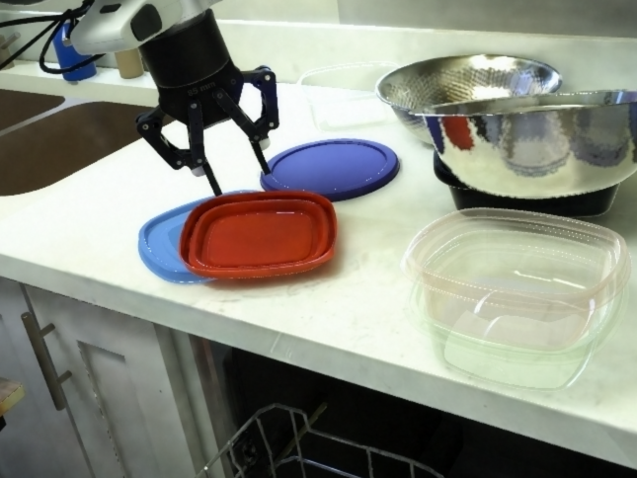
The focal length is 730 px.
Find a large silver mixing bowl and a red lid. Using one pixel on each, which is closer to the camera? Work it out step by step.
Large silver mixing bowl: pixel (581, 162), depth ≈ 69.0 cm
Red lid: pixel (279, 230), depth ≈ 82.4 cm
Compare the depths: 69.0 < 82.4
Closer to the camera: large silver mixing bowl
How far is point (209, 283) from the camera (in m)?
0.766
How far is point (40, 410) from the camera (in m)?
1.055
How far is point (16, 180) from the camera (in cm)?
139.5
